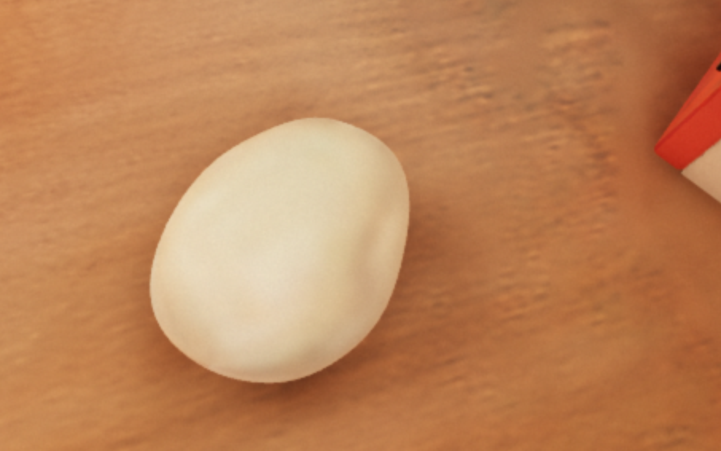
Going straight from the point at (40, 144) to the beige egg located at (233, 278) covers 2.7 in.
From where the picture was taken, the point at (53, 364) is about 6.3 in away.
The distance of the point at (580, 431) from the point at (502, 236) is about 1.8 in.
